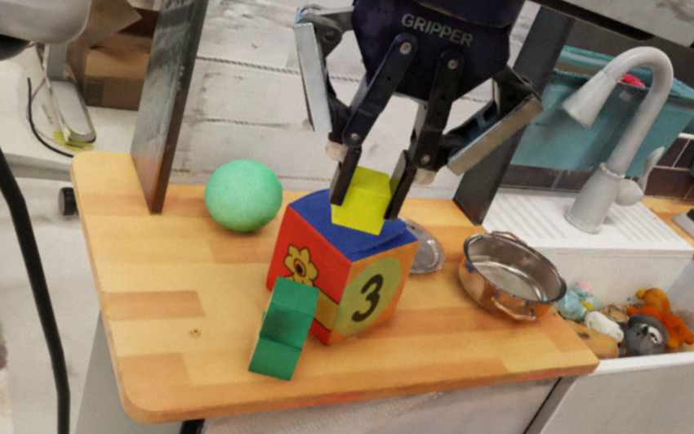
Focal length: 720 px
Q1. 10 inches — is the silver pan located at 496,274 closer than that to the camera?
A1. Nope.

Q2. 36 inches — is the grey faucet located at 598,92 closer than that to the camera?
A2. Yep.

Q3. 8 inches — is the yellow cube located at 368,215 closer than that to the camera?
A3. Nope.

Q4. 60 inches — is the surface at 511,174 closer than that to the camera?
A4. Yep.

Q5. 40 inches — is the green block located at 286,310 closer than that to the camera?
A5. Yep.

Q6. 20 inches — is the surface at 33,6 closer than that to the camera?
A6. Nope.

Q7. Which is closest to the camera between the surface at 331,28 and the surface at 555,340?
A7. The surface at 331,28 is closer.

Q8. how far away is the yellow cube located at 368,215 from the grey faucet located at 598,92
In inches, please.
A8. Around 16.2 inches, point to point.

